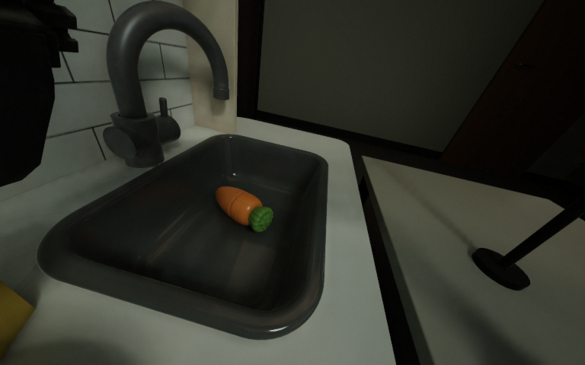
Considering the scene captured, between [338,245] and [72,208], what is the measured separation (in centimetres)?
20.2

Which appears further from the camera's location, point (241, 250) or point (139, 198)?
point (241, 250)

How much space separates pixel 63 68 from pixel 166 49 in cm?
11.2

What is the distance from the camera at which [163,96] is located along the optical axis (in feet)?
0.78

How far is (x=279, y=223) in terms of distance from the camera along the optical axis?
24.4cm

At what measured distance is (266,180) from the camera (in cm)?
30.8

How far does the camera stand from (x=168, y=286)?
0.332ft

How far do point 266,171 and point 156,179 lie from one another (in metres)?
0.15

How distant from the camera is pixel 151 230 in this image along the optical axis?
17.9 centimetres

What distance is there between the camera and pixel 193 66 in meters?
0.27

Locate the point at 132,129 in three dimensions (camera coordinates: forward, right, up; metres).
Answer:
(0.169, -0.146, 0.048)

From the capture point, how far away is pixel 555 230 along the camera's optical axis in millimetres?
255

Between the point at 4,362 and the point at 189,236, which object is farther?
the point at 189,236

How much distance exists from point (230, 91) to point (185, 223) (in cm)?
19.5

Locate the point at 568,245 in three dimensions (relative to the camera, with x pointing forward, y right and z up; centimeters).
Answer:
(41.6, 62.1, -14.1)

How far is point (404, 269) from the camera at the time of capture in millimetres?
283

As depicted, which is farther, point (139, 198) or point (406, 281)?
point (406, 281)
